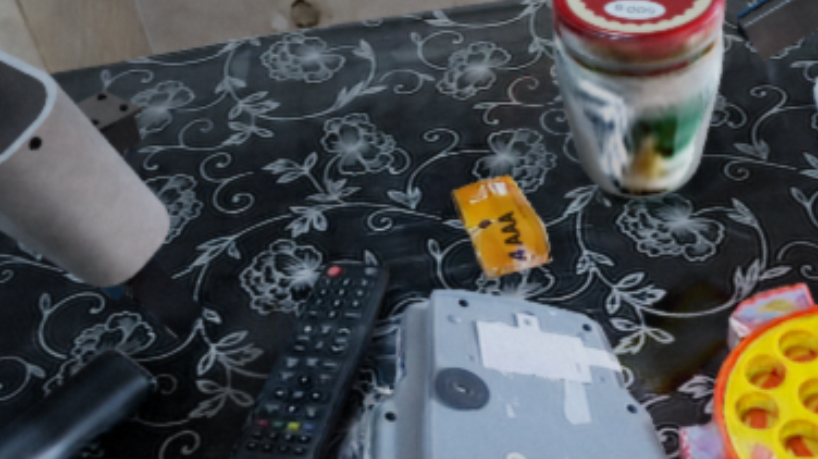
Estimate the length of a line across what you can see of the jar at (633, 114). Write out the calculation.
True size ≈ 8.8 cm
Edges: (568, 116), (711, 112)
Size in pixels = √((711 − 568)² + (116 − 112)²) = 143 px
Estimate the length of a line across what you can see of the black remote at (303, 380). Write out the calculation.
True size ≈ 4.5 cm
Edges: (272, 367), (347, 399)
Size in pixels = √((347 − 272)² + (399 − 367)²) = 82 px
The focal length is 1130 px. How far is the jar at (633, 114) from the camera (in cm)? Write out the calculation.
Distance = focal length × true size ÷ size in pixels = 1130 × 8.8 ÷ 143 = 69.5 cm
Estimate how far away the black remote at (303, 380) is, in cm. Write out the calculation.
Distance = focal length × true size ÷ size in pixels = 1130 × 4.5 ÷ 82 = 62.0 cm
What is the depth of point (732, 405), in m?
0.575
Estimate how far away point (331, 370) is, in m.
0.606
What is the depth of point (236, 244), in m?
0.717
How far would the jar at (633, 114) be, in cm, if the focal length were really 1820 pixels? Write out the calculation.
Distance = focal length × true size ÷ size in pixels = 1820 × 8.8 ÷ 143 = 112.0 cm
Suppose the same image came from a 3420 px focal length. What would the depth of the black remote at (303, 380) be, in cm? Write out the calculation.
Distance = focal length × true size ÷ size in pixels = 3420 × 4.5 ÷ 82 = 187.7 cm
